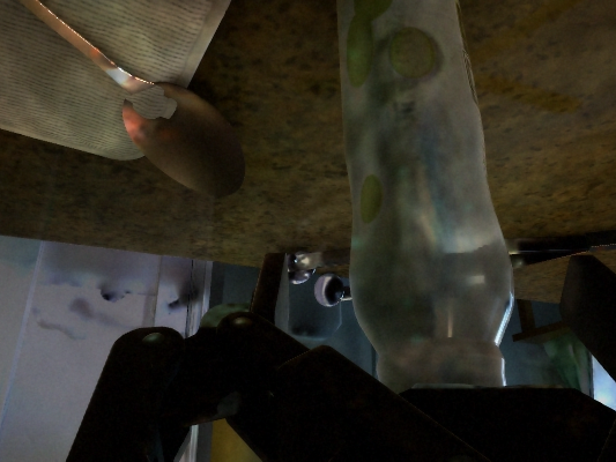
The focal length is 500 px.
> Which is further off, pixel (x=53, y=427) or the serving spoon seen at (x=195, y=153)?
pixel (x=53, y=427)
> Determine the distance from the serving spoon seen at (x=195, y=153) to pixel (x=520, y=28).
around 202 millimeters
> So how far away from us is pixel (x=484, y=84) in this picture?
around 291 millimeters
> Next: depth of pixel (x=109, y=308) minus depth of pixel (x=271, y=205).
around 1207 millimeters
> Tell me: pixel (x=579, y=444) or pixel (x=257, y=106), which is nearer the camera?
pixel (x=579, y=444)
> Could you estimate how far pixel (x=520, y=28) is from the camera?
around 253 millimeters
